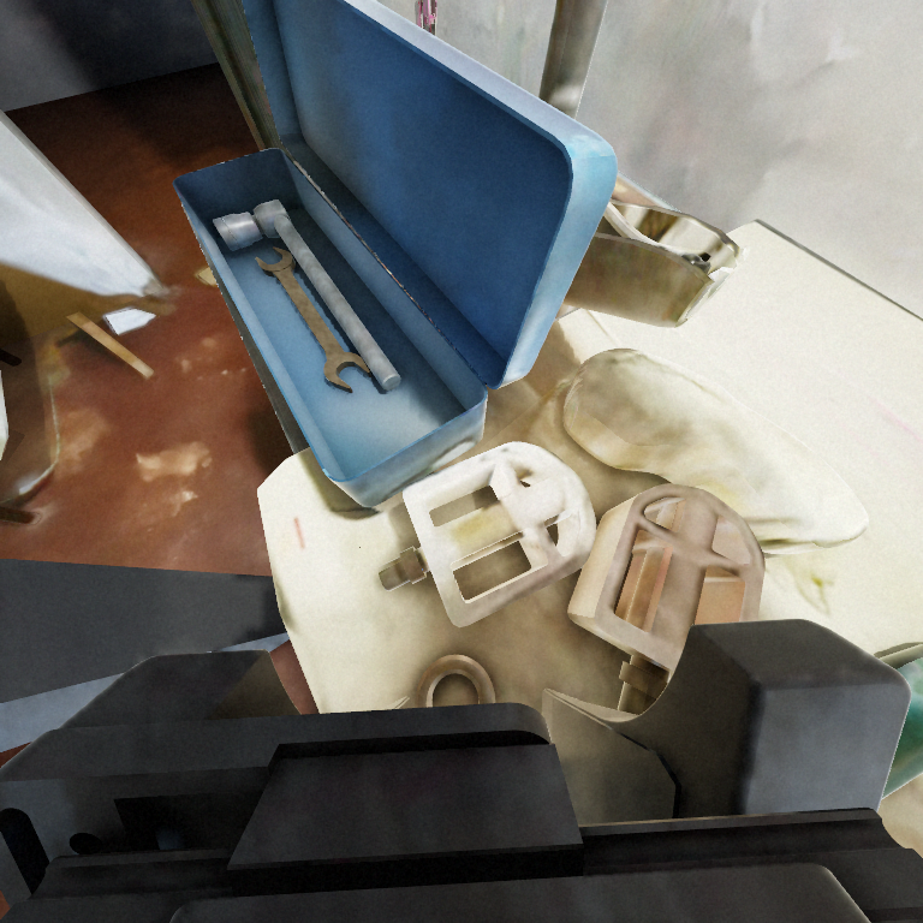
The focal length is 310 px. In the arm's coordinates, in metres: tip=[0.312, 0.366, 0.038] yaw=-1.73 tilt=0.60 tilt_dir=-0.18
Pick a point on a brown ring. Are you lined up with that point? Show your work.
Brown ring: at (478, 677)
Spot straight below the gripper: (476, 695)
Error right in the picture ≈ 0.002 m
Error up in the picture ≈ 0.008 m
Picture right, in the arm's axes = (cos(yaw), sin(yaw)) = (cos(-1.73), sin(-1.73)) = (-0.159, -0.987)
Picture up, in the arm's axes = (-sin(yaw), cos(yaw)) = (0.987, -0.159)
Move = error right × picture right + error up × picture up = 0.002 × (-0.159, -0.987) + 0.008 × (0.987, -0.159) = (0.008, -0.003) m
Target = tip + move = (0.312, 0.366) + (0.008, -0.003) = (0.320, 0.363) m
Distance to move = √(0.008² + (-0.003)²) = 0.009 m
Lined up (within 0.02 m)? 0.009 < 0.02, so yes
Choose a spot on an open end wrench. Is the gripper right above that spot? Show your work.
Open end wrench: at (303, 303)
Spot straight below the gripper: (476, 695)
Error right in the picture ≈ -0.112 m
Error up in the picture ≈ 0.249 m
Picture right, in the arm's axes = (cos(yaw), sin(yaw)) = (cos(-1.73), sin(-1.73)) = (-0.159, -0.987)
Picture up, in the arm's axes = (-sin(yaw), cos(yaw)) = (0.987, -0.159)
Move = error right × picture right + error up × picture up = -0.112 × (-0.159, -0.987) + 0.249 × (0.987, -0.159) = (0.264, 0.071) m
Target = tip + move = (0.312, 0.366) + (0.264, 0.071) = (0.576, 0.437) m
Distance to move = √(0.264² + 0.071²) = 0.273 m
Lined up (within 0.02 m)? 0.273 ≥ 0.02, so no
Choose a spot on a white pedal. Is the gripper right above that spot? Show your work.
White pedal: at (549, 502)
Spot straight below the gripper: (476, 695)
Error right in the picture ≈ 0.038 m
Error up in the picture ≈ 0.080 m
Picture right, in the arm's axes = (cos(yaw), sin(yaw)) = (cos(-1.73), sin(-1.73)) = (-0.159, -0.987)
Picture up, in the arm's axes = (-sin(yaw), cos(yaw)) = (0.987, -0.159)
Move = error right × picture right + error up × picture up = 0.038 × (-0.159, -0.987) + 0.080 × (0.987, -0.159) = (0.073, -0.050) m
Target = tip + move = (0.312, 0.366) + (0.073, -0.050) = (0.385, 0.316) m
Distance to move = √(0.073² + (-0.050)²) = 0.088 m
Lined up (within 0.02 m)? 0.088 ≥ 0.02, so no
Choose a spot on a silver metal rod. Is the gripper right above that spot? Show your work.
Silver metal rod: at (275, 226)
Spot straight below the gripper: (476, 695)
Error right in the picture ≈ -0.143 m
Error up in the picture ≈ 0.329 m
Picture right, in the arm's axes = (cos(yaw), sin(yaw)) = (cos(-1.73), sin(-1.73)) = (-0.159, -0.987)
Picture up, in the arm's axes = (-sin(yaw), cos(yaw)) = (0.987, -0.159)
Move = error right × picture right + error up × picture up = -0.143 × (-0.159, -0.987) + 0.329 × (0.987, -0.159) = (0.347, 0.089) m
Target = tip + move = (0.312, 0.366) + (0.347, 0.089) = (0.659, 0.455) m
Distance to move = √(0.347² + 0.089²) = 0.358 m
Lined up (within 0.02 m)? 0.358 ≥ 0.02, so no
